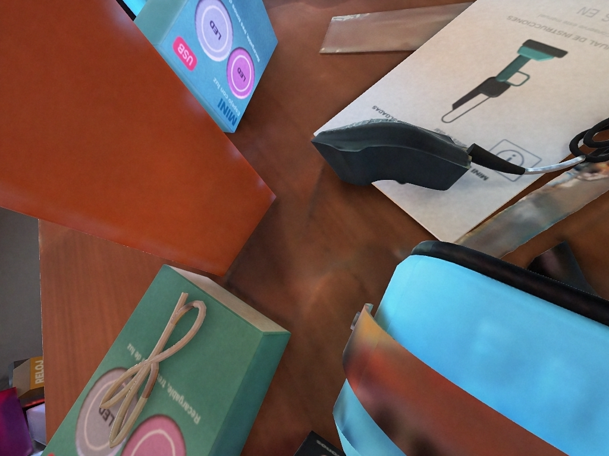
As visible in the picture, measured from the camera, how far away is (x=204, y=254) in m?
0.162

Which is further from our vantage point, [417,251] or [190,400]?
[190,400]

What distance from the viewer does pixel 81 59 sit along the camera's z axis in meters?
0.080

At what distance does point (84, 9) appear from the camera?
75 millimetres

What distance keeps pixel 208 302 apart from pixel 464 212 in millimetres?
158

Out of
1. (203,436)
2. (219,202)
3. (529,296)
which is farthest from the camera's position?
(219,202)

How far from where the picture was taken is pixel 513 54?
0.180 meters

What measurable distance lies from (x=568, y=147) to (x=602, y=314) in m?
0.137

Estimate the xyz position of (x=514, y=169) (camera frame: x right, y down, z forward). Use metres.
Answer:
(0.116, -0.032, 0.139)

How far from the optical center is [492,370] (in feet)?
0.203

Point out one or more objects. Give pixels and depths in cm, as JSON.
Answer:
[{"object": "dark grey charger adapter", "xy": [392, 148], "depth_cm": 13.7}, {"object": "long clear sleeve", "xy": [373, 28], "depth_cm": 23.7}, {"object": "beige cord", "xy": [137, 383], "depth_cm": 12.5}, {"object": "black cable", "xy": [482, 158], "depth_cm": 14.0}]

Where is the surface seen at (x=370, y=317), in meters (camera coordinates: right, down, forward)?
(0.020, 0.027, 0.075)

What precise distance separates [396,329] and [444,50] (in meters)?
0.229

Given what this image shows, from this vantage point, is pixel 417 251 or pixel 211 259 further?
pixel 211 259

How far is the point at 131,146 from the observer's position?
10.2 cm

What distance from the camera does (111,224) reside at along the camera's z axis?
10.8cm

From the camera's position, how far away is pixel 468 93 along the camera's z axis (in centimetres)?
18.0

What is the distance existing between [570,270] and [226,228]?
0.194m
